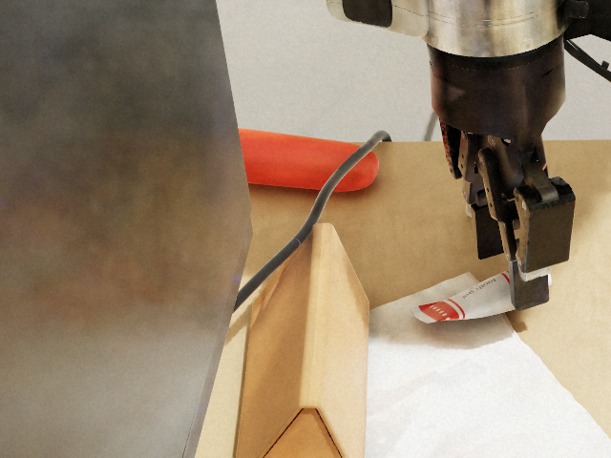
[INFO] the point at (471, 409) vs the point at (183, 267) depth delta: 26.8 cm
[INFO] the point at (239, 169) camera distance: 99.7 cm
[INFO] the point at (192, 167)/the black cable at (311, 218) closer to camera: The point at (192, 167)
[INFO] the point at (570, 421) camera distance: 114.0 cm
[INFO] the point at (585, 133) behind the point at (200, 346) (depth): 135.5 cm
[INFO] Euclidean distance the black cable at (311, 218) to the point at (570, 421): 19.5 cm
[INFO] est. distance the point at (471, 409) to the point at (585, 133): 115.4 cm
